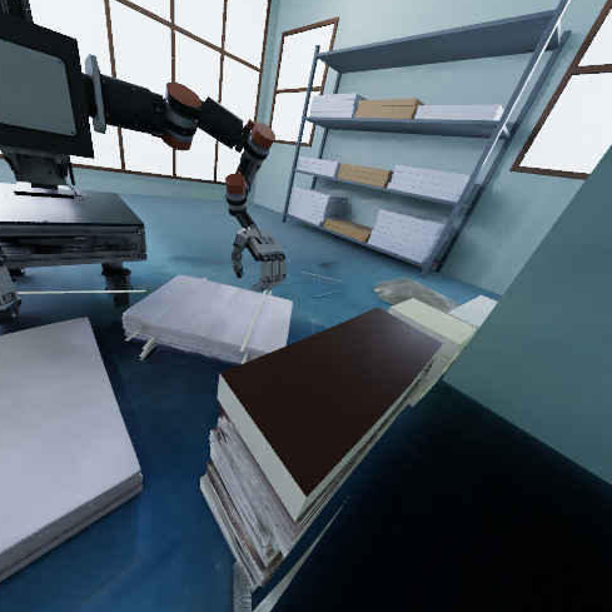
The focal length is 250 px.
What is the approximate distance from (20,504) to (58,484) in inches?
1.82

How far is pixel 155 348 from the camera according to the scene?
0.780 meters

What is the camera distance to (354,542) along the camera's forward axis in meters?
0.517

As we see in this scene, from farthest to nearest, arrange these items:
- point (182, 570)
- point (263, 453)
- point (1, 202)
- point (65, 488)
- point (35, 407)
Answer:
point (1, 202) → point (35, 407) → point (182, 570) → point (65, 488) → point (263, 453)

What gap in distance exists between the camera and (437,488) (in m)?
0.675

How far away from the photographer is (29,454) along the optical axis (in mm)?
375

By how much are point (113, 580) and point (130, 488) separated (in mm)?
122

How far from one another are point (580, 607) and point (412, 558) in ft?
1.039

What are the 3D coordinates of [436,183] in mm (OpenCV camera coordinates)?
(976, -981, 2141)

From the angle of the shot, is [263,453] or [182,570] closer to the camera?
[263,453]

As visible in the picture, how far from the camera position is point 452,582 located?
20.48 inches

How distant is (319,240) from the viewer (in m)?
2.727

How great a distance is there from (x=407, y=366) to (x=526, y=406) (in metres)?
0.688

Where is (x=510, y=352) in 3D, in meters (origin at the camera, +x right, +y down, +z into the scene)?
(0.646, 0.151, 0.934)

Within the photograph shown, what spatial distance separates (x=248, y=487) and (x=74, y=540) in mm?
332

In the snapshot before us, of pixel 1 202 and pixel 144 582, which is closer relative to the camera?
pixel 144 582

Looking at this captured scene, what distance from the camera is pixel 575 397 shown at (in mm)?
865

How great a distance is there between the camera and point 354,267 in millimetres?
2166

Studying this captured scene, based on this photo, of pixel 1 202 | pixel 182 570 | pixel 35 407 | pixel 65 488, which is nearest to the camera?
pixel 65 488

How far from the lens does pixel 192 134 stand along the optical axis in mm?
883

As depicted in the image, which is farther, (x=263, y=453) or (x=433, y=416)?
(x=433, y=416)

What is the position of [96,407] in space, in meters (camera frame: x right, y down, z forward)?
(-0.475, 0.226, 0.484)

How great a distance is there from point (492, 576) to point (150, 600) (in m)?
0.634
